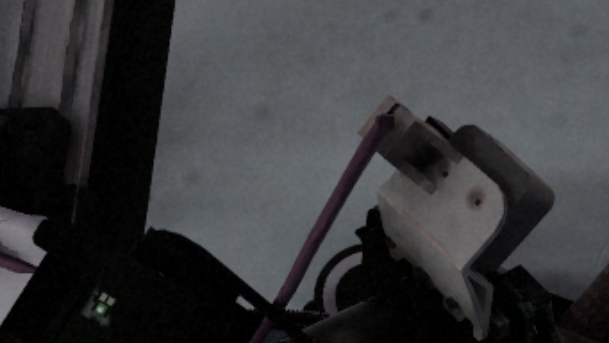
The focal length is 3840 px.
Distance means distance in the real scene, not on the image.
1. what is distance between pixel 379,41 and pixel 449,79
around 0.05 metres
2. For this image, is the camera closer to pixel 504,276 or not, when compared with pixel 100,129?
yep
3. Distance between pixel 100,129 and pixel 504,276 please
around 0.56 metres
